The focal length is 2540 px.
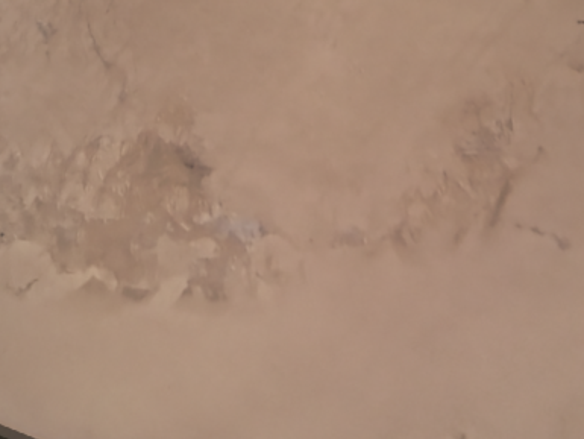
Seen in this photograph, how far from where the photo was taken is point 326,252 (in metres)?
1.047

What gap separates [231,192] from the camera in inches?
41.97

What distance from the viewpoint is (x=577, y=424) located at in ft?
3.267

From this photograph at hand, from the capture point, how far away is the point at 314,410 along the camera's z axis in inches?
39.65

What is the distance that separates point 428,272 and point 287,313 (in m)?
0.060

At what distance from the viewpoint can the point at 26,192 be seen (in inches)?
42.24

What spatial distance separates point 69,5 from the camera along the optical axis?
1.126 m

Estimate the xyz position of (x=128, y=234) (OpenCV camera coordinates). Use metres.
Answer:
(-0.068, 0.006, 1.058)

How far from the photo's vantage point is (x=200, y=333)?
3.379 ft

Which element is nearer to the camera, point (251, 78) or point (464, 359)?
point (464, 359)

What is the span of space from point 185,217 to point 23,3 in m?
0.138

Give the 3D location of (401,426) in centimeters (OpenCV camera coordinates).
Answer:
(4.3, 8.1, 100.1)

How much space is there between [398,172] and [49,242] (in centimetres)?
14.8

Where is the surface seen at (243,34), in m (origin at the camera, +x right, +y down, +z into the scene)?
(-0.021, -0.081, 1.111)

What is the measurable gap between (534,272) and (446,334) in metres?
0.046

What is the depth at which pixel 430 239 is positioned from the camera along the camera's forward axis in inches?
41.21

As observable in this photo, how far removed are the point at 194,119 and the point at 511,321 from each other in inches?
6.61

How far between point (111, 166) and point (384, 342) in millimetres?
145

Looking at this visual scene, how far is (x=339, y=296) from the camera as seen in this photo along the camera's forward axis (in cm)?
103.5
